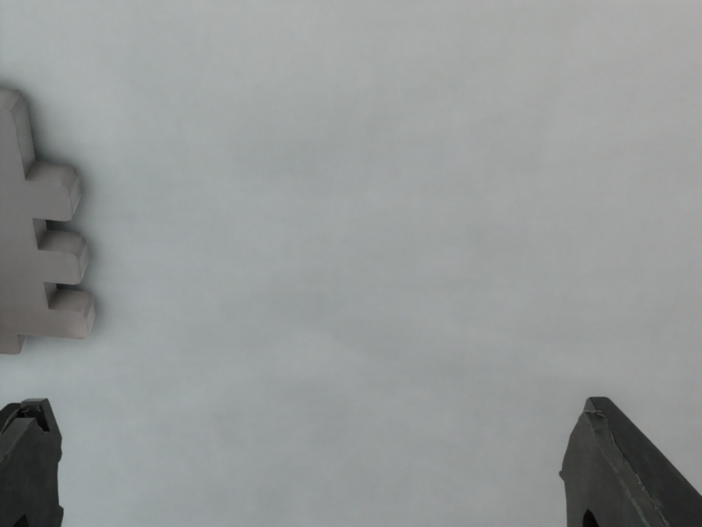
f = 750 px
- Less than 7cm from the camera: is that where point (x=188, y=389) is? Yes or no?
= no
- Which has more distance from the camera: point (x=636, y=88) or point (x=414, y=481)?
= point (x=414, y=481)
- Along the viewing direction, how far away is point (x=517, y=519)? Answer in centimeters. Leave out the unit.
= 18.8
